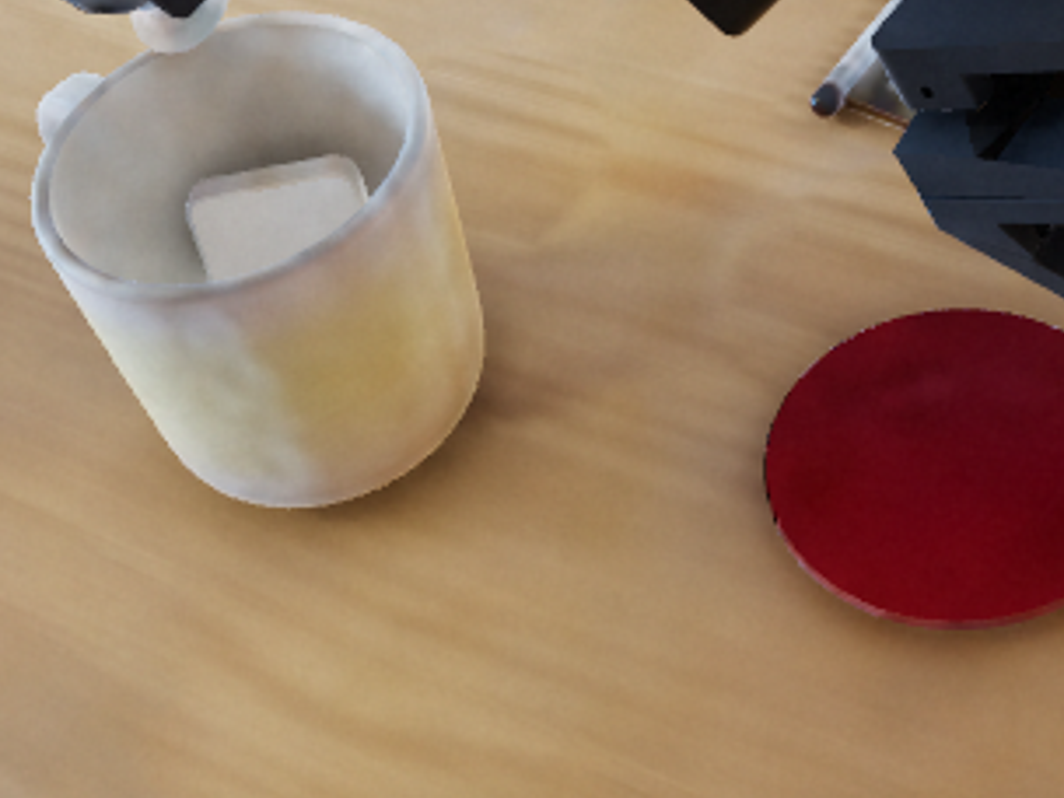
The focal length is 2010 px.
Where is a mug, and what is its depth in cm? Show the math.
Pixel: (113, 180)
Edges: (91, 324), (454, 203)
Span in the image = √((454 − 91)² + (324 − 203)²) = 383 px
True span ≈ 8.0 cm
Depth = focal length × true span ÷ span in the image = 2010 × 8.0 ÷ 383 = 42.0 cm
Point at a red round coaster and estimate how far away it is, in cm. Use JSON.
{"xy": [925, 519], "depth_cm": 42.8}
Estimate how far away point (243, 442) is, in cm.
43.5
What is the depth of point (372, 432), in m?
0.441
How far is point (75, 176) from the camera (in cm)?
44.4
